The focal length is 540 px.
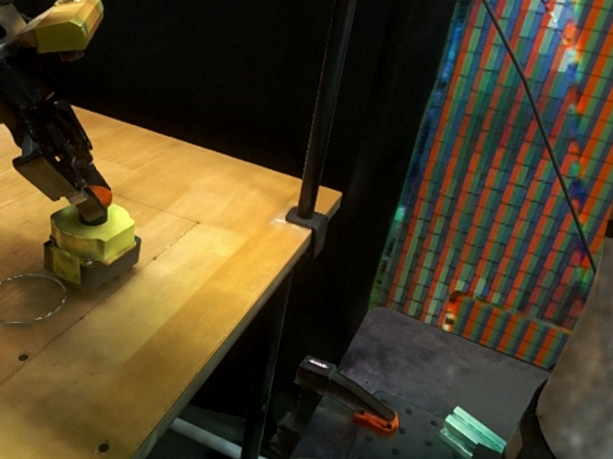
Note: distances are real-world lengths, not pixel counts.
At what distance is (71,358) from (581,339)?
443 mm

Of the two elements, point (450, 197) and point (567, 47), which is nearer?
point (567, 47)

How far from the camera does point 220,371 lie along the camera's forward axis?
1.386 m

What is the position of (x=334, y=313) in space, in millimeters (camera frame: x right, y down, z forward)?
(64, 191, 1245)

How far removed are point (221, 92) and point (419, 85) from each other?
0.365 metres

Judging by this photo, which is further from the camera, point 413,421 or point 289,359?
point 289,359

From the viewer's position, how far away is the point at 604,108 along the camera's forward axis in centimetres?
94.1

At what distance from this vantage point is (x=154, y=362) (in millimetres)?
536

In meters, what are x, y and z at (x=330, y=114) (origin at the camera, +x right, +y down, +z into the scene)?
(0.032, -0.153, 0.713)

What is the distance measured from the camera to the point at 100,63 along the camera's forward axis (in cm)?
101.3

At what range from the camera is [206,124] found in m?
1.046

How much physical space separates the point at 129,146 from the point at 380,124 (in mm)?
455

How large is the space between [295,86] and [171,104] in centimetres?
25.0

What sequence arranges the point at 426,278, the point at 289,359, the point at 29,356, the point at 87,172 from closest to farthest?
the point at 29,356 < the point at 87,172 < the point at 426,278 < the point at 289,359

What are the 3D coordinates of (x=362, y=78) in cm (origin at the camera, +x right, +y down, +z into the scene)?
(10.0, -27.1, 96.0)

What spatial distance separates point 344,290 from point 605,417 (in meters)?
0.936

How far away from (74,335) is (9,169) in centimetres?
38.2

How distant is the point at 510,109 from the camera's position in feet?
3.270

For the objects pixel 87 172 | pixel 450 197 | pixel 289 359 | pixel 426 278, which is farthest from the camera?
pixel 289 359

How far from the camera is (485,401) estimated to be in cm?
58.6

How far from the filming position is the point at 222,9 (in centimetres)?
92.8

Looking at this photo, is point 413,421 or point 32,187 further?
point 32,187

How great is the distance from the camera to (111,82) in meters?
1.025
